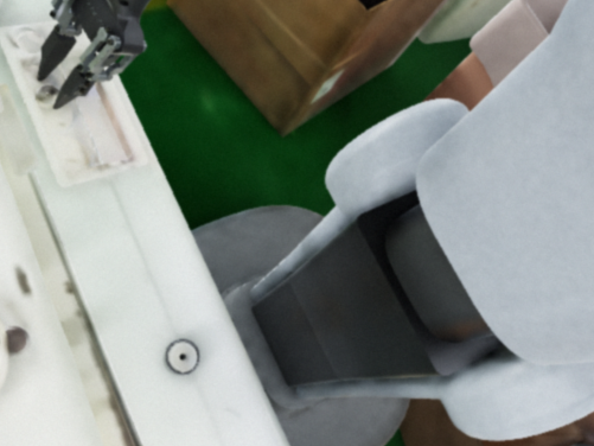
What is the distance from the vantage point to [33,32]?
1.700 feet

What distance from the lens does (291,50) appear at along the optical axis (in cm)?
131.8

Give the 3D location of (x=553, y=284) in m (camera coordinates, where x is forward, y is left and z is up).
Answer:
(0.309, -0.139, -0.034)

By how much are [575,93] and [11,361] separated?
0.281m

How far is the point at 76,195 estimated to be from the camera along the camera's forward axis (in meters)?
0.475

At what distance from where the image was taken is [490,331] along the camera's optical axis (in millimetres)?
422

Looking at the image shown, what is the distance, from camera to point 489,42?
1127mm

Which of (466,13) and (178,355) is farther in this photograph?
(466,13)

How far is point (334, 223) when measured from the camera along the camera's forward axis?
21.64 inches

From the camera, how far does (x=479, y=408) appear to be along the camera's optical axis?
1.416 ft

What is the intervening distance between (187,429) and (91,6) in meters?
0.370

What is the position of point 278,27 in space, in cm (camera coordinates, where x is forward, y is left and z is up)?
(130.4, 4.8, 47.7)

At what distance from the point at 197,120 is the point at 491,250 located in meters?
1.205

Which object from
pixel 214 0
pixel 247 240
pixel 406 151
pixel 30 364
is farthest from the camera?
pixel 214 0

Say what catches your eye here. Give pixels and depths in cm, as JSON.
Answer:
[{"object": "large carton", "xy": [321, 6], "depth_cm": 118.4}]

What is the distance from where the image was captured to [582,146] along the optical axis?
0.268 metres

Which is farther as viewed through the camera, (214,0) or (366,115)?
(366,115)

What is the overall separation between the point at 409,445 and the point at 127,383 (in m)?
1.050
